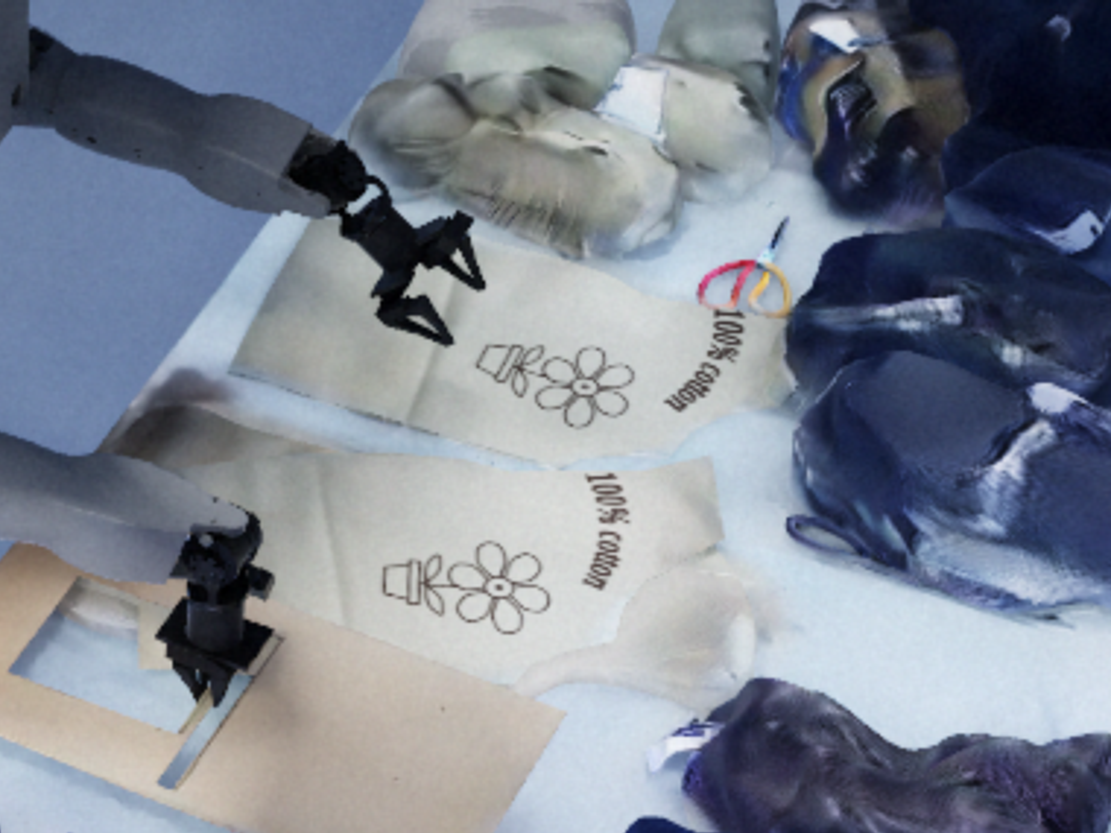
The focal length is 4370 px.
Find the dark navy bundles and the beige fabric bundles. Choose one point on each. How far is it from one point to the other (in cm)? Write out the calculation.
Dark navy bundles: pixel (901, 428), depth: about 482.5 cm
Beige fabric bundles: pixel (495, 176), depth: about 518.9 cm
Offset across the image: about 55.7 cm
Depth offset = 518.9 - 482.5 = 36.4 cm
Distance = sqrt(offset across the image^2 + depth offset^2) = sqrt(55.7^2 + 36.4^2) = 66.5 cm
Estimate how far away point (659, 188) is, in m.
5.164
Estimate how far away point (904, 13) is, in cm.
540.0
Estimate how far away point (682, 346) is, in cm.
507.3
